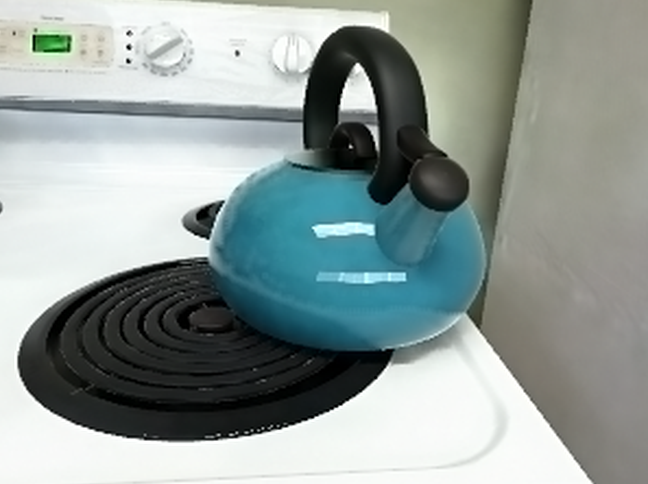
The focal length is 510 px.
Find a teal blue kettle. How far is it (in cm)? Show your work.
Pixel: (356, 267)
Edges: (292, 343), (427, 123)
Apparent span = √((427 - 292)² + (343 - 123)²) = 258 px
Actual span ≈ 14.7 cm
Depth = focal length × actual span / apparent span = 510 × 14.7 / 258 = 29.1 cm
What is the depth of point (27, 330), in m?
0.338
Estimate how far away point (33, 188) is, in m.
0.678
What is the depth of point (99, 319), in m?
0.343
